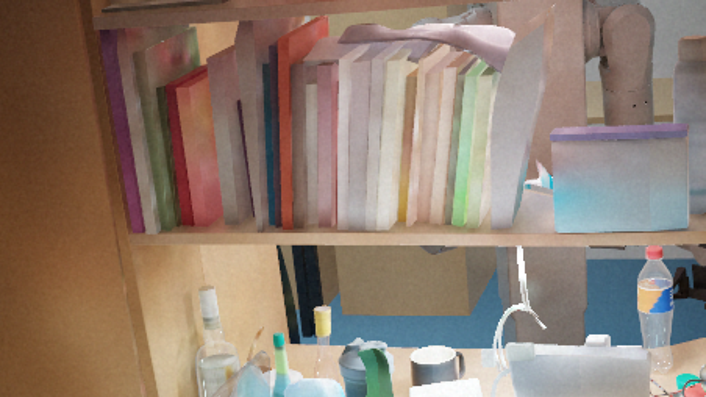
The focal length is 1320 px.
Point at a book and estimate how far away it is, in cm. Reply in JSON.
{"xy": [236, 185], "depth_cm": 219.4}
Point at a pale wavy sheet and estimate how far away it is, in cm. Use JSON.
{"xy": [480, 39], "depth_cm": 207.3}
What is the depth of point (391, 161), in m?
2.055
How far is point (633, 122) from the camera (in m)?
3.027
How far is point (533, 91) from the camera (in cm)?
195.7
